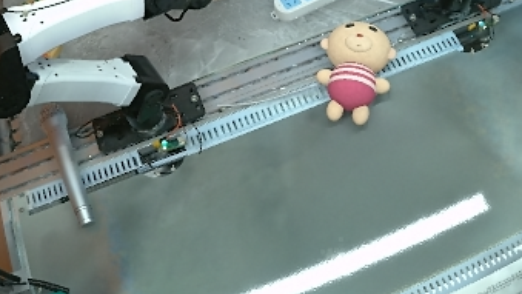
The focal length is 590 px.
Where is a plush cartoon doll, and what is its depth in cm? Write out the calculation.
Location: (351, 62)
Edge pixels: (350, 110), (362, 21)
Span in pixels = sqrt((362 - 350)^2 + (110 - 21)^2) = 90 px
True span: about 15.4 cm
Depth = focal length * true span / span in pixels = 590 * 15.4 / 90 = 101.0 cm
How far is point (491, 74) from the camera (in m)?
1.025
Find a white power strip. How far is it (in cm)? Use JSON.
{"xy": [287, 0], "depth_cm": 109.5}
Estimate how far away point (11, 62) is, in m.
0.653
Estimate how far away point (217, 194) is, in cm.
95.6
